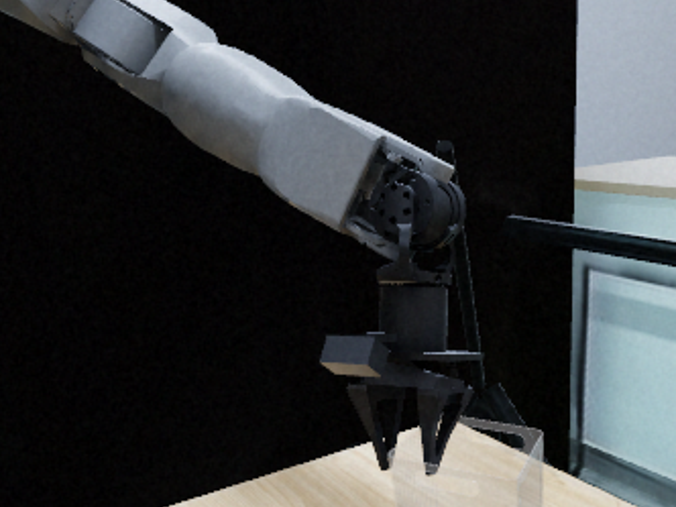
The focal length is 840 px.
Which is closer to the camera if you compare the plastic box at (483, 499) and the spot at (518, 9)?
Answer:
The plastic box at (483, 499).
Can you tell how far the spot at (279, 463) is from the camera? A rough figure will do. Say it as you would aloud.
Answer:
Two hundred twenty centimetres.
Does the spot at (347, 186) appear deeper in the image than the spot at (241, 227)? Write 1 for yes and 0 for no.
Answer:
0
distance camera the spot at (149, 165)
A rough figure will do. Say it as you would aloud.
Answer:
One hundred eighty-seven centimetres.
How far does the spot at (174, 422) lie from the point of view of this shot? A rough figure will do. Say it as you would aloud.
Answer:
One hundred ninety-eight centimetres.
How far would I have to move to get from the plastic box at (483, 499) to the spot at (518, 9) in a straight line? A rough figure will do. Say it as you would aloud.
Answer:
One hundred forty-four centimetres.
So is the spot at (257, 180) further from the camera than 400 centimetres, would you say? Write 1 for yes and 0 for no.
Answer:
0
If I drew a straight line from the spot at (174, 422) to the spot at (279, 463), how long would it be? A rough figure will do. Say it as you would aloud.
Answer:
Thirty-six centimetres.
